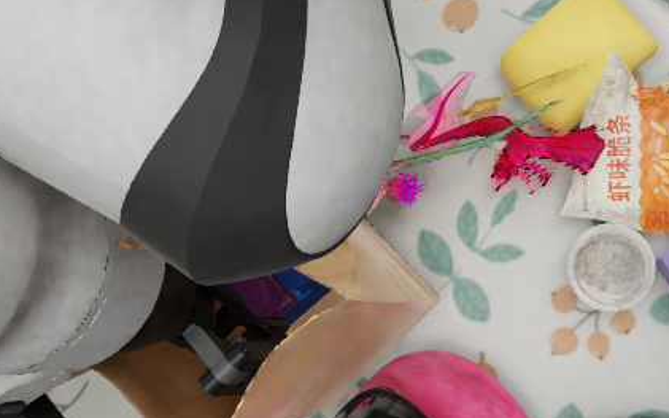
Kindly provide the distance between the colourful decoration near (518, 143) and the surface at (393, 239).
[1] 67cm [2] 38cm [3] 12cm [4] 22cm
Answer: 3
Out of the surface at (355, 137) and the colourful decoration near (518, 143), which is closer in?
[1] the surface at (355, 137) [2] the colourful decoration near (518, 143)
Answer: 1
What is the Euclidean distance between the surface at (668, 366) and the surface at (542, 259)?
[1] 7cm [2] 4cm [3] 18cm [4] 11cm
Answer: 4
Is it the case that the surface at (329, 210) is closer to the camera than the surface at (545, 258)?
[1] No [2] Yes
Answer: 2
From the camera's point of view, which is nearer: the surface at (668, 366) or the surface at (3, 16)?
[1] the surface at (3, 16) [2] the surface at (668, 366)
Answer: 1
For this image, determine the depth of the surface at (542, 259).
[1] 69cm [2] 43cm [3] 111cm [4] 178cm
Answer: 1
